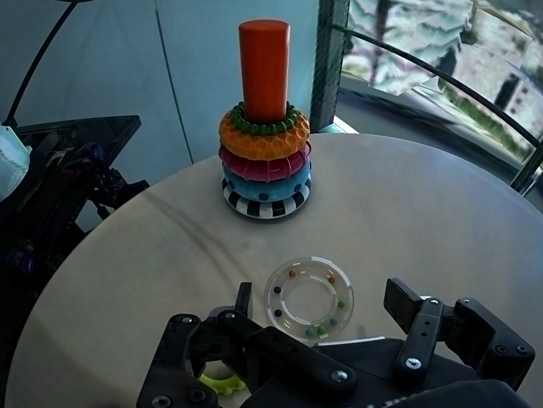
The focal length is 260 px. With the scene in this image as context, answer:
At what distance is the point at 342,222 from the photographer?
288 millimetres

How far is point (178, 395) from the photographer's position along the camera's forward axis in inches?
2.22

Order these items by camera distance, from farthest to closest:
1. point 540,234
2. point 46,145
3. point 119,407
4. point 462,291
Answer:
1. point 46,145
2. point 540,234
3. point 462,291
4. point 119,407

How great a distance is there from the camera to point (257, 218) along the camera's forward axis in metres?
0.291

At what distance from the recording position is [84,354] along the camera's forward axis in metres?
0.183

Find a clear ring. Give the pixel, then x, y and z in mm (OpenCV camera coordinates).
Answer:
[316, 332], at (37, 105, 193)

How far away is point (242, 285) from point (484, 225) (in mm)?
348

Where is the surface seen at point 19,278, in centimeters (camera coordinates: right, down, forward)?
(-41.1, 12.1, 26.7)

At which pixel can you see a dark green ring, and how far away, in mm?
(289,117), 225 mm

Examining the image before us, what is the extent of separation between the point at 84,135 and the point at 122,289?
47.0 cm

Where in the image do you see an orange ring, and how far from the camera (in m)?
[296,141], 0.222 m

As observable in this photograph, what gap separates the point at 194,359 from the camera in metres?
0.097

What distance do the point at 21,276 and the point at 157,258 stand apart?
291 millimetres

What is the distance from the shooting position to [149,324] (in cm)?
21.2

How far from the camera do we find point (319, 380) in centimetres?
6.2

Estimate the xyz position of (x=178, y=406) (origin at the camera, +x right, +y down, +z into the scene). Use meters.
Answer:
(-0.025, 0.055, 0.052)

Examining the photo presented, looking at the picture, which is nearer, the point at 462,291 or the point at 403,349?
the point at 403,349

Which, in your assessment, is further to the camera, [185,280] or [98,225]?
[98,225]

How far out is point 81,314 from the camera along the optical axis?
210mm

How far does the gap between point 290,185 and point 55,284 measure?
0.303 m
